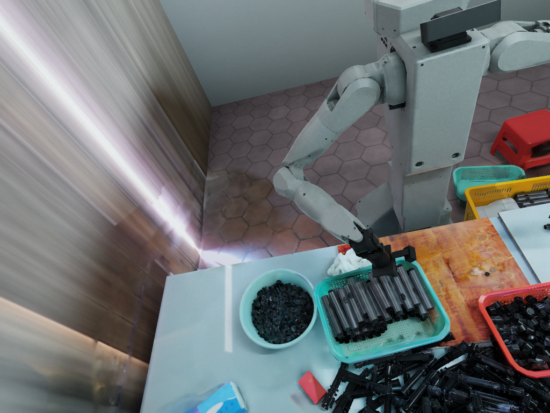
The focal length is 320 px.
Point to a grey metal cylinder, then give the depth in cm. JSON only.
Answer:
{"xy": [368, 286], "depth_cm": 115.1}

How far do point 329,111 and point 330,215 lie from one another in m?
0.34

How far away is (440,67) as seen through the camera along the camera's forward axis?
84.4 centimetres

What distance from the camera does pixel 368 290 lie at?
1.13 m

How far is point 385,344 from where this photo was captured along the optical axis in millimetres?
1101

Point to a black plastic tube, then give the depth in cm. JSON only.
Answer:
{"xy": [435, 389], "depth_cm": 92.2}

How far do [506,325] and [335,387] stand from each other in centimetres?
57.6

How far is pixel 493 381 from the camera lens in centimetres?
89.0

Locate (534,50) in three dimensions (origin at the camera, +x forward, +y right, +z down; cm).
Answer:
(91.0, 73.5, -44.3)

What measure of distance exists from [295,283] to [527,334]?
2.524 feet

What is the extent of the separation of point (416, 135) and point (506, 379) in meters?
0.74

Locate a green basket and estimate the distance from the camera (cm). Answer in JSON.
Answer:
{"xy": [514, 170], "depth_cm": 205.5}

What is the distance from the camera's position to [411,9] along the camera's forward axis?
87.6 centimetres

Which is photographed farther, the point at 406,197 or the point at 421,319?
the point at 406,197

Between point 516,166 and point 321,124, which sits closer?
point 321,124

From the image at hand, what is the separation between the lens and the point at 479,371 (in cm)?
90.7

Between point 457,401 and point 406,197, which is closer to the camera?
point 457,401

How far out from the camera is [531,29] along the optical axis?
96.8 cm

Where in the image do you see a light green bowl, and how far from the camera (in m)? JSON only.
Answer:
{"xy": [290, 274], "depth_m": 1.290}

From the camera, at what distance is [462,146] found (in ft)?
3.46

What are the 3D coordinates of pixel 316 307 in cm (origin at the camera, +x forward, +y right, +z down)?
(116.1, 14.9, 36.7)
